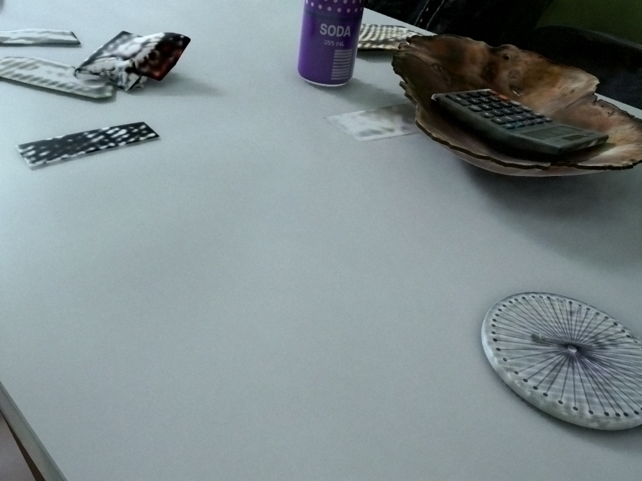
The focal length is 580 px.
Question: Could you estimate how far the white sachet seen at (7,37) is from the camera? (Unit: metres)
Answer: 0.66

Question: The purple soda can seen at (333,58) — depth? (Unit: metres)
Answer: 0.64

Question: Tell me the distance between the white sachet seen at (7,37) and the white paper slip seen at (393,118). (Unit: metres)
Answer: 0.44

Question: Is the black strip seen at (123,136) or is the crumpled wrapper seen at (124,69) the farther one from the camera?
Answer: crumpled wrapper

